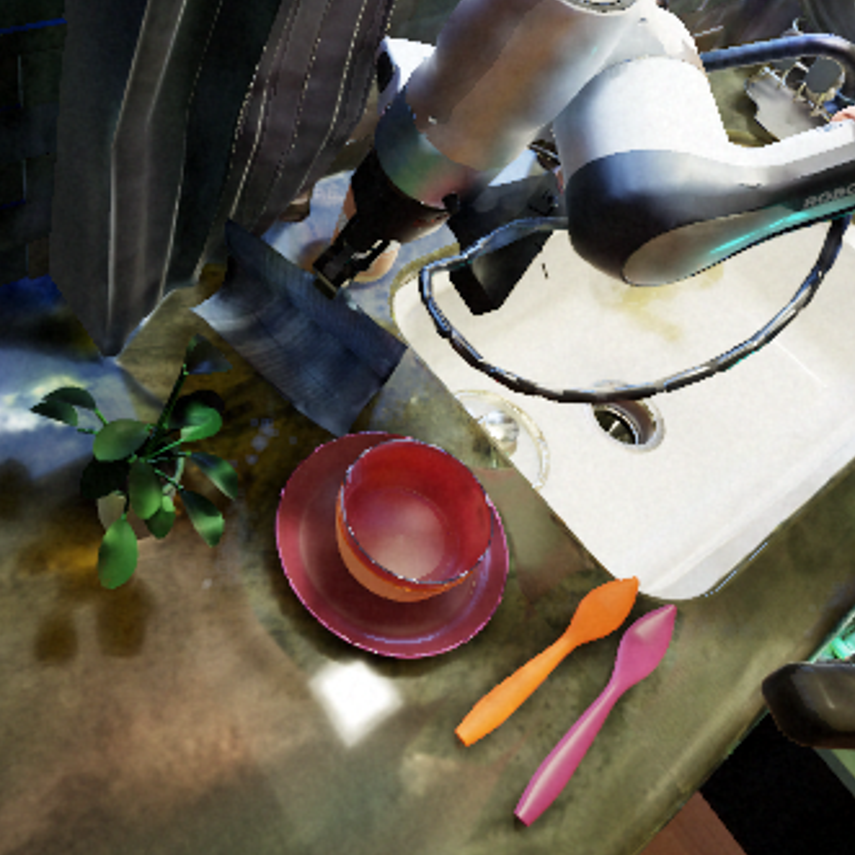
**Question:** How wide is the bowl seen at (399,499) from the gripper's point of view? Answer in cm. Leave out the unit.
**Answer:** 11.8

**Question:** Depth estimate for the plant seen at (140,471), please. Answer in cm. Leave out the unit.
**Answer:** 60.9

